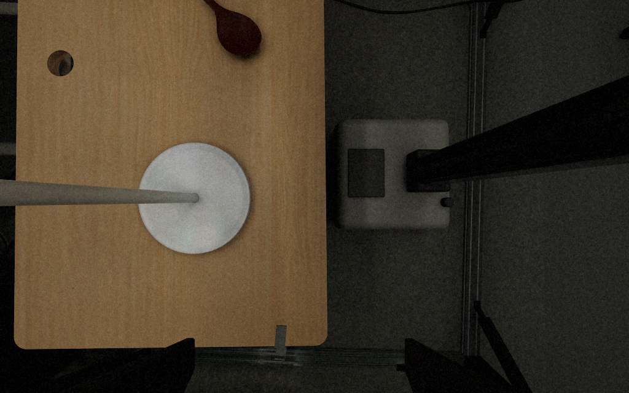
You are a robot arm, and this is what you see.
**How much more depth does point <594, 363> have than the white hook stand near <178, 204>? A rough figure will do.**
0.63 m

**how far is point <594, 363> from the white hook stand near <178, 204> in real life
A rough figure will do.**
1.99 m

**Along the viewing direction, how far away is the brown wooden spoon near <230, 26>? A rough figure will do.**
0.37 m

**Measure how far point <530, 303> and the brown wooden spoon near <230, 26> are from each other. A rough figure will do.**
1.66 m

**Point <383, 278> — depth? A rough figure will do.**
0.99 m

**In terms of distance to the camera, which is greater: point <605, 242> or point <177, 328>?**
Point <605, 242>

